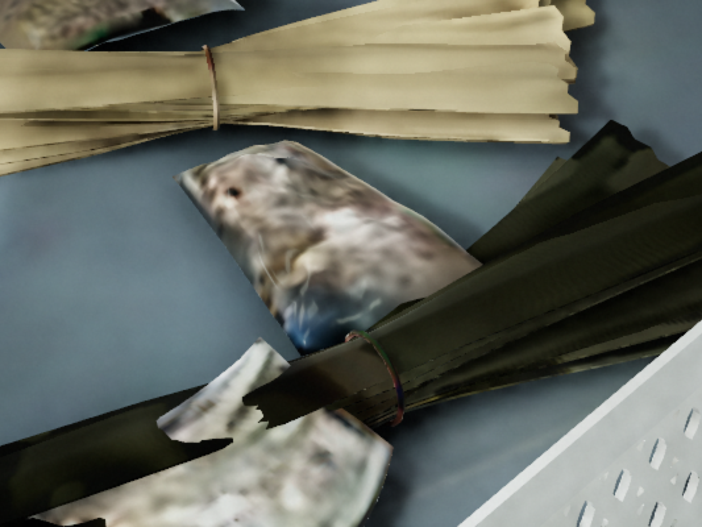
What is the depth value of the spot at column 254, row 385, in centimetres? Format: JSON
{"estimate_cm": 53.8}
What is the depth value of the spot at column 369, row 506, in centimetres? Format: JSON
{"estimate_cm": 52.0}
What is the depth value of the spot at column 262, row 100, in centimetres? Format: JSON
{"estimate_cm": 63.7}
What is the depth value of the spot at column 133, row 12, in centimetres? Format: JSON
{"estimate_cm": 66.6}
What is the depth value of the spot at column 310, row 211, in centimetres? Format: JSON
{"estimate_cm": 58.8}
What is the depth value of the spot at column 361, row 399, in centimetres? Format: JSON
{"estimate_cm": 54.2}
Give me the depth of the spot at column 27, row 33. (Unit: centimetres) Format: JSON
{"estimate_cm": 66.0}
Please compute the straight-line distance between the spot at column 361, row 399 and the spot at column 310, row 211. (Unit: centimetres) Format: JSON
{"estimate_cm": 6.5}
